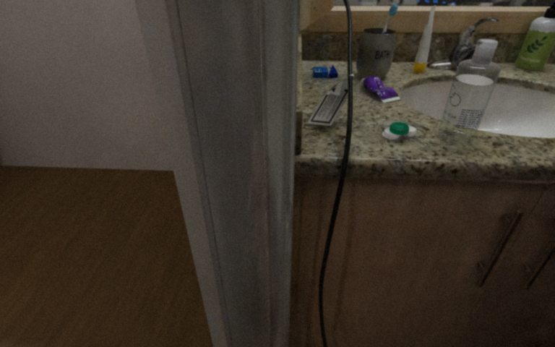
Let me know the depth of the spot at pixel (501,279).
Answer:
68.6 centimetres
Could you estimate how far the clear bottle at pixel (472,106) is from the camera?
Answer:
50.4 centimetres
What's the length of the vector from the clear bottle at pixel (472,106) to the green soap bottle at pixel (540,53)?
Answer:
54.9 centimetres
